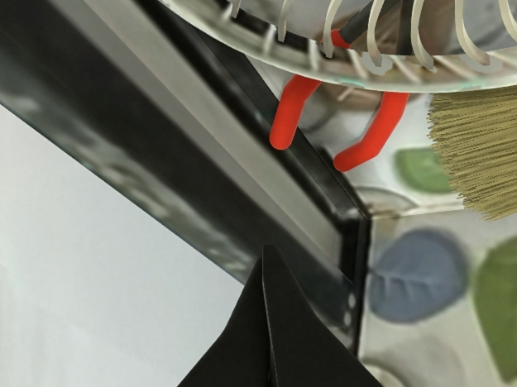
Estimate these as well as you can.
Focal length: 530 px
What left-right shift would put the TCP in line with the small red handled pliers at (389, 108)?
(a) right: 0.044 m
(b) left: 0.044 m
(a)
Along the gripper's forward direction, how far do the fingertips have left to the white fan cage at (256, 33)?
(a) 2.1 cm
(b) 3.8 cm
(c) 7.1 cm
(c)
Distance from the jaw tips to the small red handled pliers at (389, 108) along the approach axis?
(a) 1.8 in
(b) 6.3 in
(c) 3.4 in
(c)
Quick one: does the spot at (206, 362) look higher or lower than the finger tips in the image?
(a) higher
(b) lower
(b)
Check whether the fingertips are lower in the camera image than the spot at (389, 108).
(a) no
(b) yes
(b)
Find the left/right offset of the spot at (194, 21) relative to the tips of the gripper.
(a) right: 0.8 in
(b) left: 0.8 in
(b)
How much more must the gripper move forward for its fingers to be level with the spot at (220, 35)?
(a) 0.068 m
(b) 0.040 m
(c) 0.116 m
(a)
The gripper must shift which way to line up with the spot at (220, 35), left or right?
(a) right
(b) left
(b)
